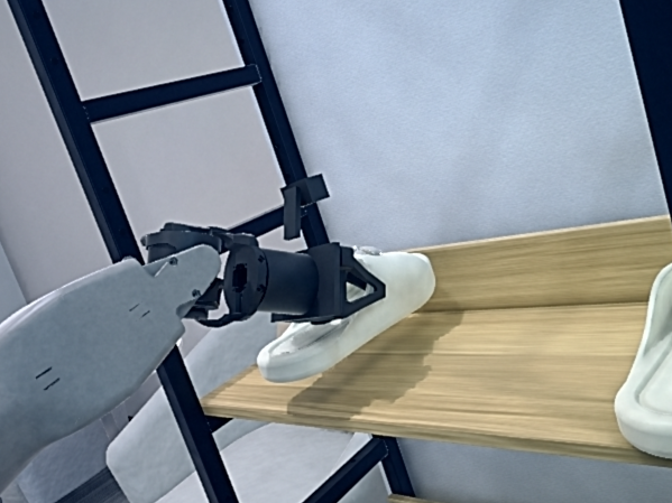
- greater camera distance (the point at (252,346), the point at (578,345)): the point at (252,346)
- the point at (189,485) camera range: 1.577 m
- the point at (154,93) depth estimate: 0.757 m
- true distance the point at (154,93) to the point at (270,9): 0.208 m
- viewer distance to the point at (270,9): 0.861 m
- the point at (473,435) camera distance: 0.511 m
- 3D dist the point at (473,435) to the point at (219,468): 0.367 m
